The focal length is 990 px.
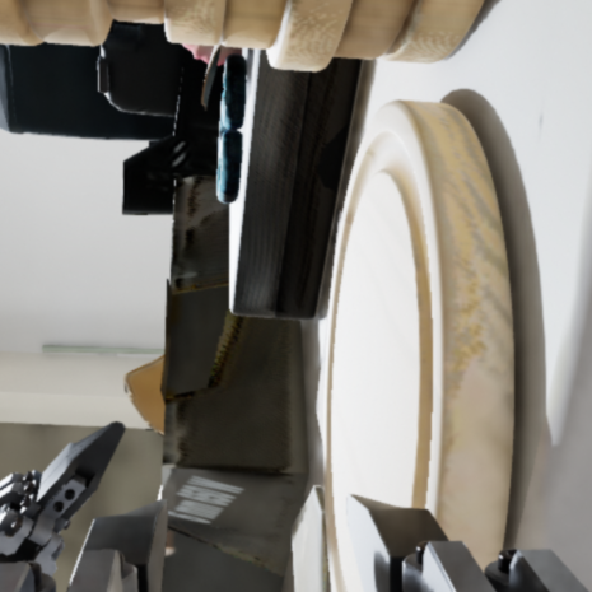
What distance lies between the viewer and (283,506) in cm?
65.6

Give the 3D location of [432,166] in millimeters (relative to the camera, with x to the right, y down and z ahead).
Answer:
(38, -37, 280)

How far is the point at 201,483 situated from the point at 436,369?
1.302 ft

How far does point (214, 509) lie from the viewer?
65.6 cm

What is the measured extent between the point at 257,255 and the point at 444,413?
344 mm

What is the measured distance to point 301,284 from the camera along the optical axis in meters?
0.604

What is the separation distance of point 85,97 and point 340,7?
595mm

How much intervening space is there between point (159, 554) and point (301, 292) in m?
0.413

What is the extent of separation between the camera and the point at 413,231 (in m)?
0.296

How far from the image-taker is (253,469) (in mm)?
624

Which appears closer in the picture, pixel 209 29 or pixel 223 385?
pixel 209 29

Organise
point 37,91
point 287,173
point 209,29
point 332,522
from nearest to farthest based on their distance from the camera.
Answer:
point 209,29 < point 332,522 < point 287,173 < point 37,91

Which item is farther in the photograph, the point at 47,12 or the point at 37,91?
the point at 37,91

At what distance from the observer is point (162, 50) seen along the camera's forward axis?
775 millimetres

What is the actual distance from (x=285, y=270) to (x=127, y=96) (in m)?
0.286

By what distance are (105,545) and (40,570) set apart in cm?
2.2

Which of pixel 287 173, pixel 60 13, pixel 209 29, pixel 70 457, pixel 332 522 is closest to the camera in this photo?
pixel 60 13

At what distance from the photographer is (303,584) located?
56.7 centimetres

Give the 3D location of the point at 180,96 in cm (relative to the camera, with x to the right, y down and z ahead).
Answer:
(-9.3, -16.1, 79.1)

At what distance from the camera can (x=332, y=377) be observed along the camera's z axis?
0.429m

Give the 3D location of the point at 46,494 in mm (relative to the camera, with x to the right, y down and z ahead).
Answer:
(-129, 102, 509)

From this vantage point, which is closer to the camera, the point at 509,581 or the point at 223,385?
the point at 509,581

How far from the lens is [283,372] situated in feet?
2.227
